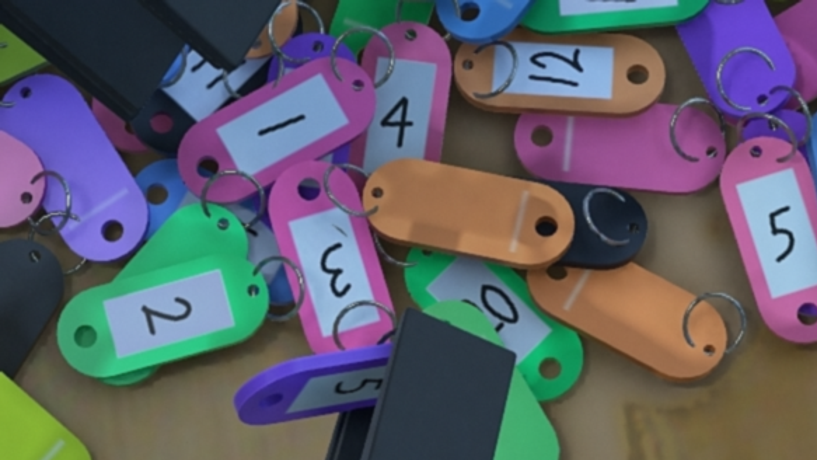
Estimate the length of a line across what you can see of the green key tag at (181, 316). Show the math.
Real size ≈ 2.2 cm
Opposite edges: (168, 266), (193, 356)
Apparent size = sqrt((193 - 168)^2 + (356 - 266)^2) = 93 px
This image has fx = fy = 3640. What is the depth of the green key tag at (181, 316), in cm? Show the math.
Distance from the camera = focal length * real size / apparent size = 3640 * 2.2 / 93 = 86.1 cm
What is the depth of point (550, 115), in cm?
85.0
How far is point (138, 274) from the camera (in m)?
0.84
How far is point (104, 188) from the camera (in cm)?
84.2
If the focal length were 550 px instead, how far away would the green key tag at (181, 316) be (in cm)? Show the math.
Distance from the camera = focal length * real size / apparent size = 550 * 2.2 / 93 = 13.0 cm
